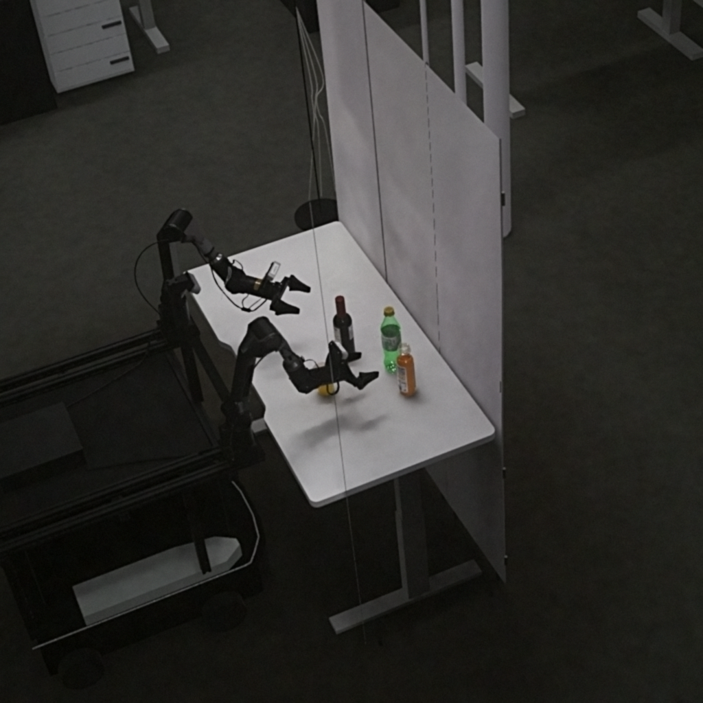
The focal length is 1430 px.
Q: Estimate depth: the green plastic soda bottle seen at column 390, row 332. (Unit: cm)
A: about 436 centimetres
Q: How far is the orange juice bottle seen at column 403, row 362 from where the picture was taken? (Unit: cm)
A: about 431 centimetres
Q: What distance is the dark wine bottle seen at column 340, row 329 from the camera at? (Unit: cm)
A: about 445 centimetres
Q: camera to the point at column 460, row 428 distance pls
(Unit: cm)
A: about 428 centimetres
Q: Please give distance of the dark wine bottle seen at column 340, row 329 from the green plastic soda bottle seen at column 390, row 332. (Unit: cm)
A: about 18 centimetres
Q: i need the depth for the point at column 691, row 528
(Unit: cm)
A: about 488 centimetres
